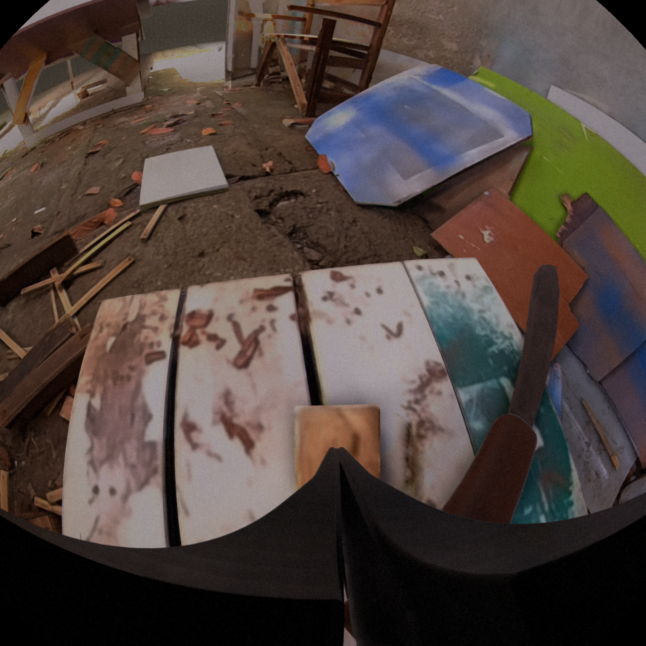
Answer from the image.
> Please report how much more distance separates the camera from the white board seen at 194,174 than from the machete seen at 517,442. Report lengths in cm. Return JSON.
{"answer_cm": 67.9}
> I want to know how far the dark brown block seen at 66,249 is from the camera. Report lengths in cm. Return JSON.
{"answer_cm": 54.4}
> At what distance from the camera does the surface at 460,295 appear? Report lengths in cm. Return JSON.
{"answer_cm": 20.9}
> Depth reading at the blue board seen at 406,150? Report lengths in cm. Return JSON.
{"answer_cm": 80.8}
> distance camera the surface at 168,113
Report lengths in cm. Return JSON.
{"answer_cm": 125.7}
